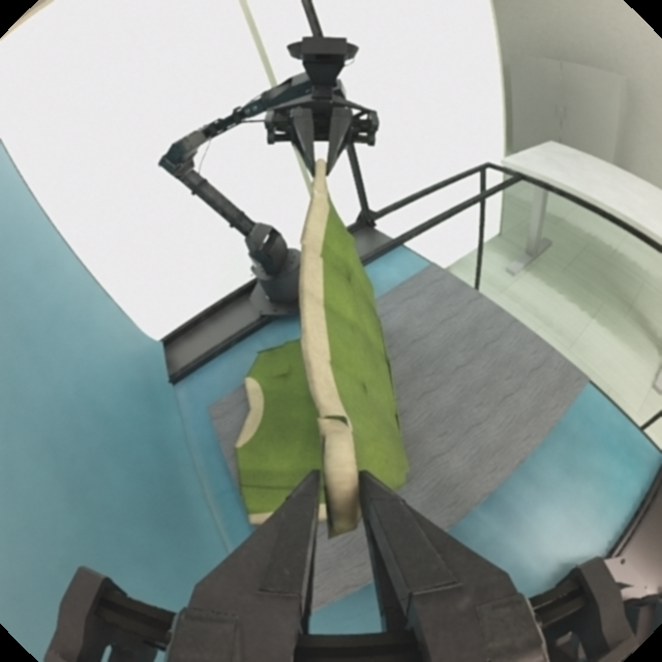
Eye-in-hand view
From this vantage point, how far off is the shirt @ [316, 426] in inches? Number only. 16.0
Estimate the distance from the camera to the surface at [372, 392]. (in inches) Number only. 10.0
Need to know if the surface at [303, 353] is further from the camera than the surface at [412, 420]. nope
From the camera, how far is the surface at [579, 553] in inches? Number only. 10.0
Please report the distance between the lens and the surface at [60, 284]. (in inches) Number only. 16.1
What's the as-the-crow-flies distance from the surface at [303, 353] to the shirt @ [316, 426] in inches? Number only. 9.4
